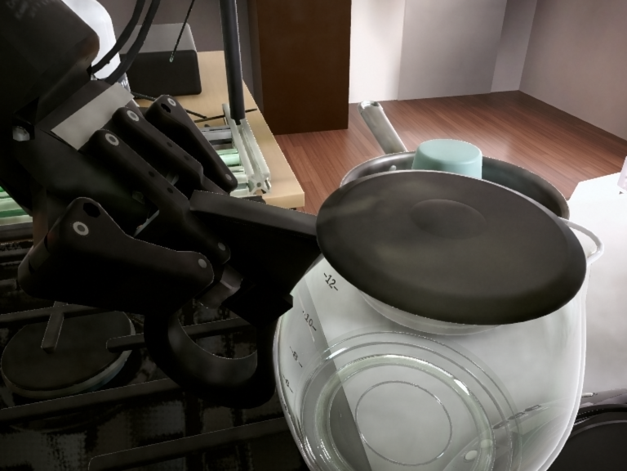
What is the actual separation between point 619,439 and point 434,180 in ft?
0.628

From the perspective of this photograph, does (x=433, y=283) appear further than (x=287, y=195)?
No

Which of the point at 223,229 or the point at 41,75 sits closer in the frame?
the point at 41,75

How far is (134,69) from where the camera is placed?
3.855ft

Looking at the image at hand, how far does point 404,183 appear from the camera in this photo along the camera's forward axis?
23.5 centimetres

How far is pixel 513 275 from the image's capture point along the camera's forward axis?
0.179 m

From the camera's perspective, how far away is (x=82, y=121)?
0.605 ft

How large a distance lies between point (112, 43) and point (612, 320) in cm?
67.9

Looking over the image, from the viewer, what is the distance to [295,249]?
0.210 m

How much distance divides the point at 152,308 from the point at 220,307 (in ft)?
0.970

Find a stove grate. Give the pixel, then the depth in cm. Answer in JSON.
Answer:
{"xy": [135, 458], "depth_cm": 29.1}

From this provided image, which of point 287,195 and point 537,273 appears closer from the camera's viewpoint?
point 537,273

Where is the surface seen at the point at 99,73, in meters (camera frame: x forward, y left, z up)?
(0.658, 0.288, 0.218)

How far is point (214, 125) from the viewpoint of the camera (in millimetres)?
1054

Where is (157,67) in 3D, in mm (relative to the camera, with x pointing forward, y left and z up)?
(1186, 377, 407)

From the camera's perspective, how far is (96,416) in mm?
391

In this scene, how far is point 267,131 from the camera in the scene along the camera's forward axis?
1021 millimetres

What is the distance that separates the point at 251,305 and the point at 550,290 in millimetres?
122
